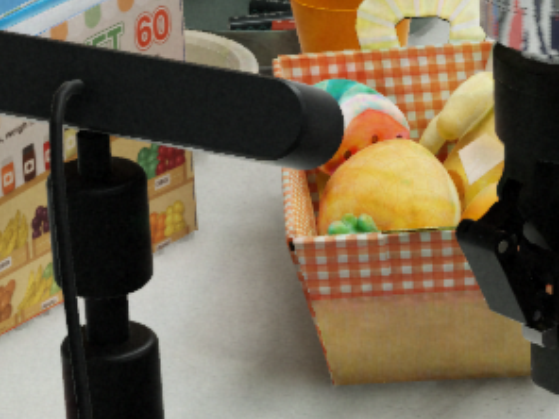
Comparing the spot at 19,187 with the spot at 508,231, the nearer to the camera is the spot at 508,231.
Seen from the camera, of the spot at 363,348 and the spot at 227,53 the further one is the spot at 227,53.
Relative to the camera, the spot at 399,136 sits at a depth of 6ft.
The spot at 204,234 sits 6ft from the camera.
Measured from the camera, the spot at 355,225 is 6ft away.
